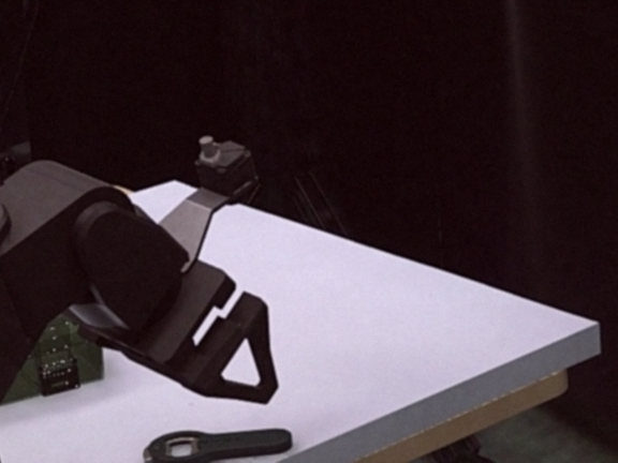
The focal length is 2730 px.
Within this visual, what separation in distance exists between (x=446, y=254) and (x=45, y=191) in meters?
1.89

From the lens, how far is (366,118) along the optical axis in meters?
3.37

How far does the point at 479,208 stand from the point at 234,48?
370 mm

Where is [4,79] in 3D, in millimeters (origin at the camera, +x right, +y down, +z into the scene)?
(-320, -160, 2866)

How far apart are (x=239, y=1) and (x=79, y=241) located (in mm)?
1675

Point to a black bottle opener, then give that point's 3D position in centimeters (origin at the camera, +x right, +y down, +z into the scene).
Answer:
(252, 446), at (-3.7, 14.1, 178.1)

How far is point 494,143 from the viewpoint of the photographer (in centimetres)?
328.6

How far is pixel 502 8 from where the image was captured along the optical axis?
3.21m

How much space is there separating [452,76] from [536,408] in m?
0.42

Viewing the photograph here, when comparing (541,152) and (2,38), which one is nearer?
(2,38)

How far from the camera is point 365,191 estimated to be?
3.40 metres

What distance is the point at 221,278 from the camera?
5.209 ft

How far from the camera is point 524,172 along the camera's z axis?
3221 millimetres

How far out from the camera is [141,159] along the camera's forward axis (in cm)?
331.8

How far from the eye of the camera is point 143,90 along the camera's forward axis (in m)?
3.30

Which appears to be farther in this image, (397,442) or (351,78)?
(351,78)

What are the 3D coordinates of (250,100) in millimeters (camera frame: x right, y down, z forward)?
(-69, -155, 3211)

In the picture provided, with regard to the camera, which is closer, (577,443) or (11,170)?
(11,170)
